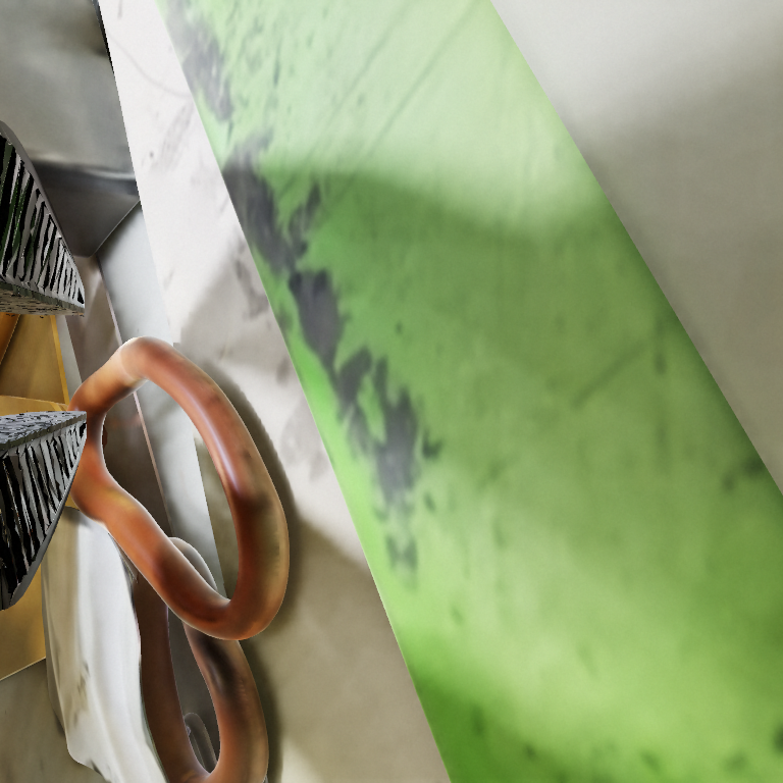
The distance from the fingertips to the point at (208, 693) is 8.9 centimeters.
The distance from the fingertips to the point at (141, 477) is 6.4 centimeters.
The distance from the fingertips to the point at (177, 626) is 8.0 centimeters.
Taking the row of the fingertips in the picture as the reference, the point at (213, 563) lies below it.
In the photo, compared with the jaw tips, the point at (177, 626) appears lower.
